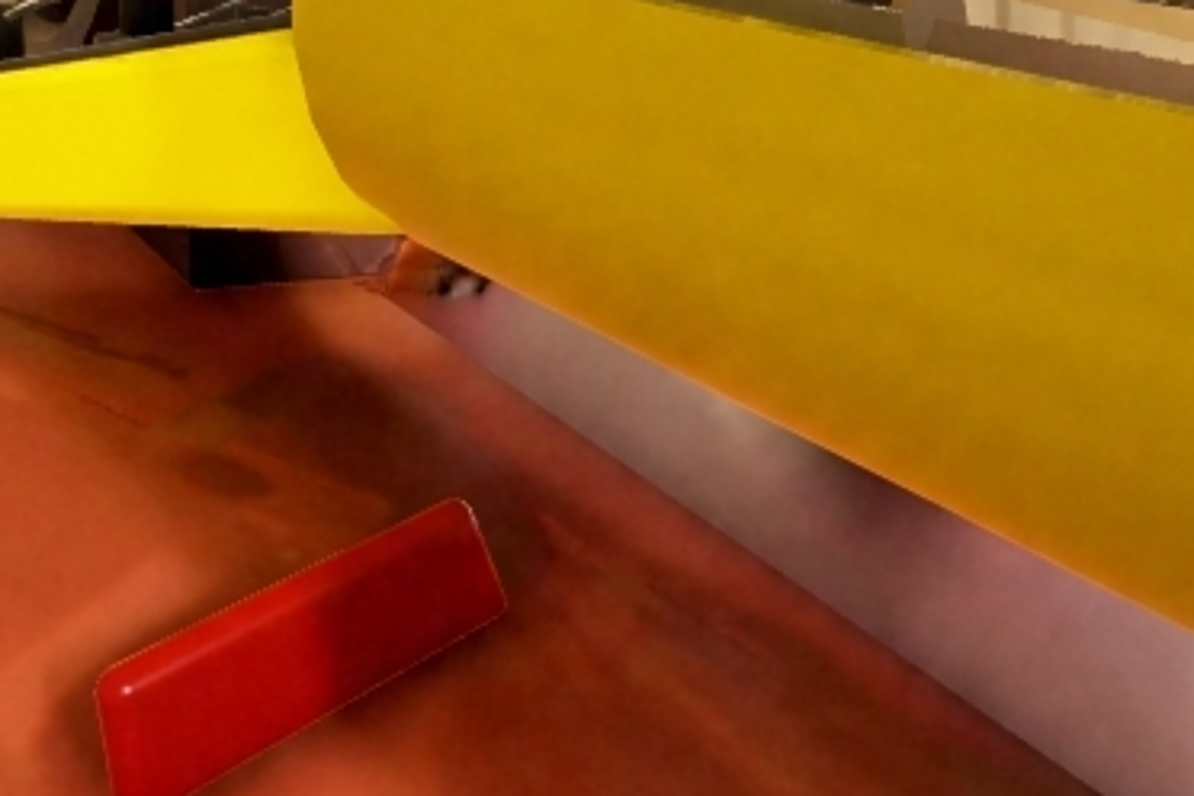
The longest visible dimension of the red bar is 4.0 cm.
